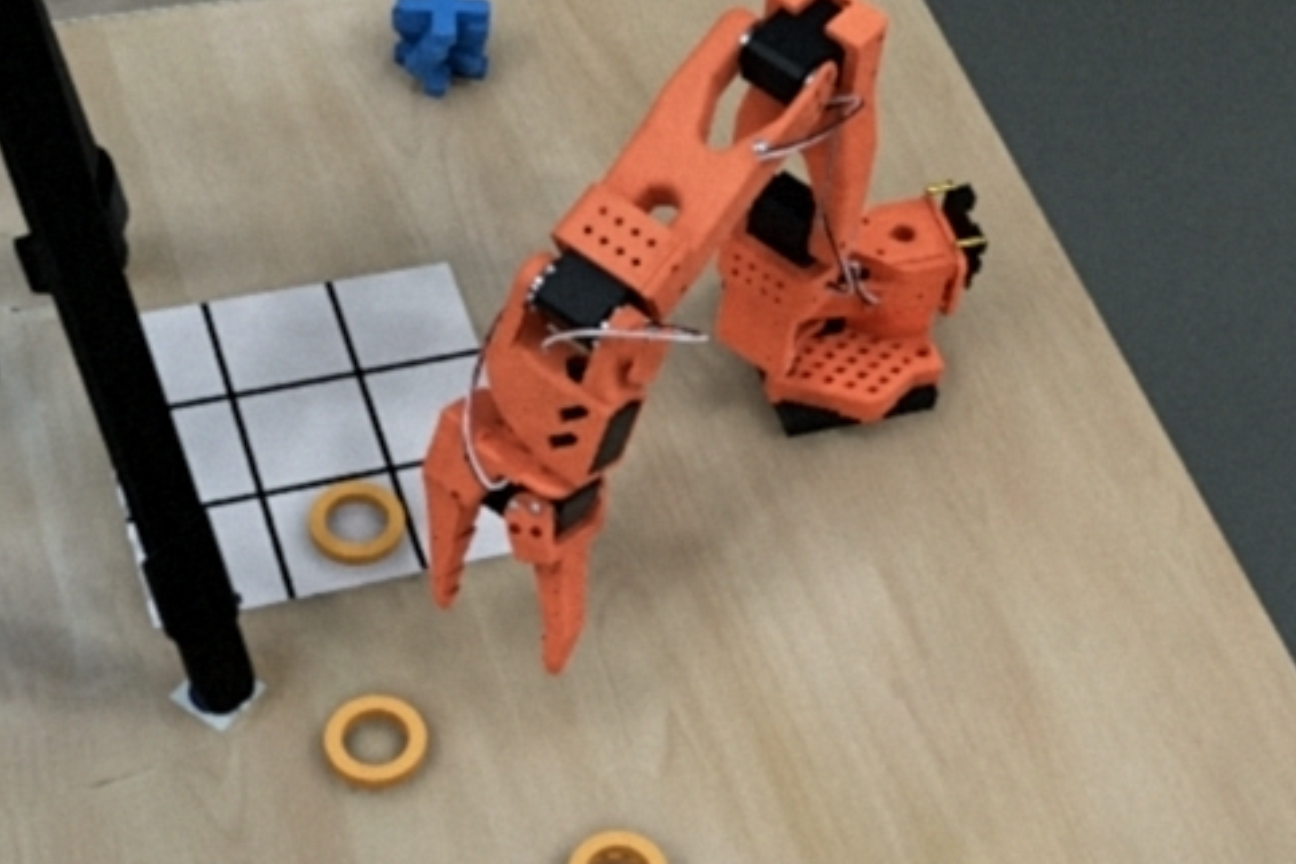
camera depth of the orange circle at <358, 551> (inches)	45
